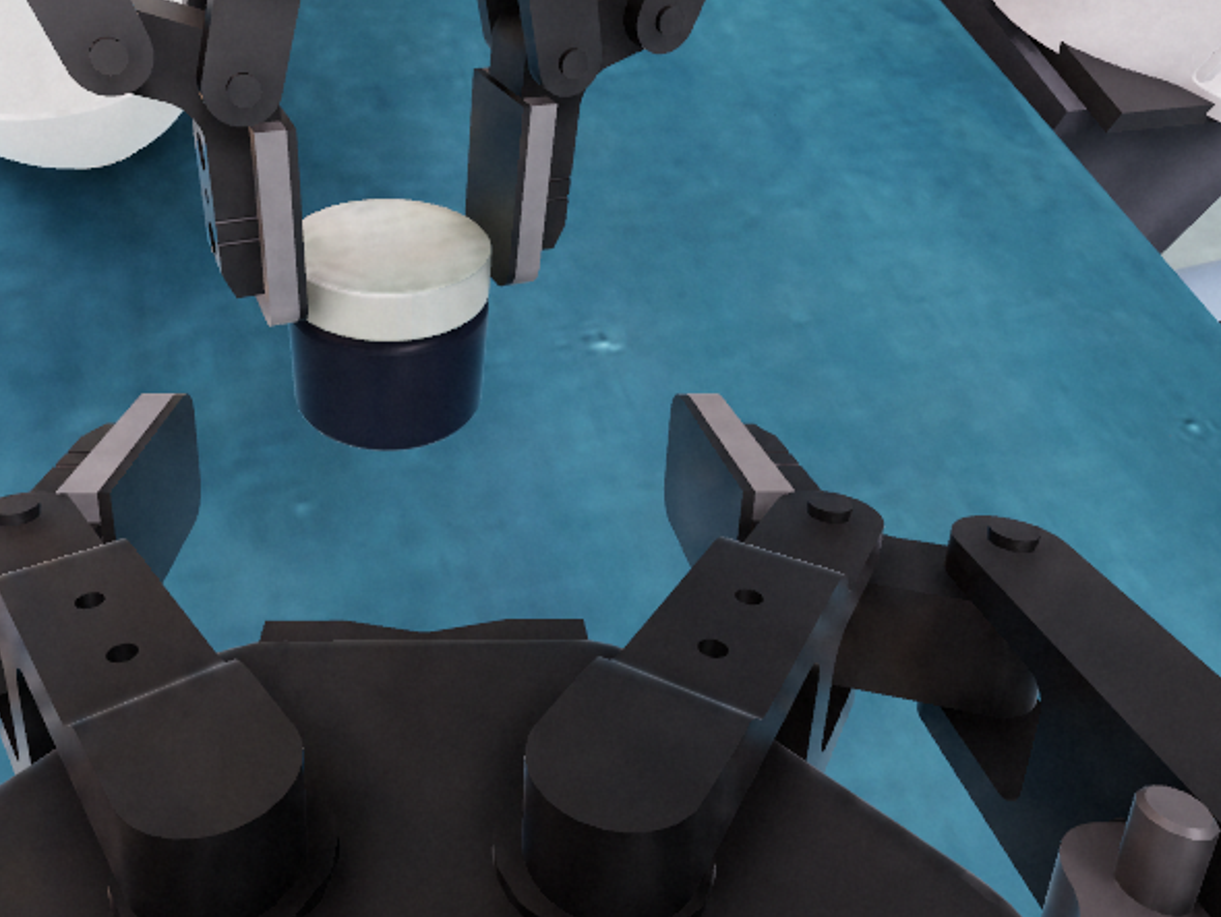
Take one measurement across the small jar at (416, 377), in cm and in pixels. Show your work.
True size ≈ 3.9 cm
Edge pixels: (294, 392), (484, 369)
Size in the image = √((484 - 294)² + (392 - 369)²) = 191 px
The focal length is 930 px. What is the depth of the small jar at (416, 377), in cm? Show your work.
Distance from the camera = focal length · true size / size in the image = 930 · 3.9 / 191 = 19.0 cm
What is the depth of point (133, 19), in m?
0.13
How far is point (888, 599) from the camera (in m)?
0.10
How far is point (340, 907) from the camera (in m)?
0.06
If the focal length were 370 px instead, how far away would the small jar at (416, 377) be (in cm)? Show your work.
Distance from the camera = focal length · true size / size in the image = 370 · 3.9 / 191 = 7.6 cm
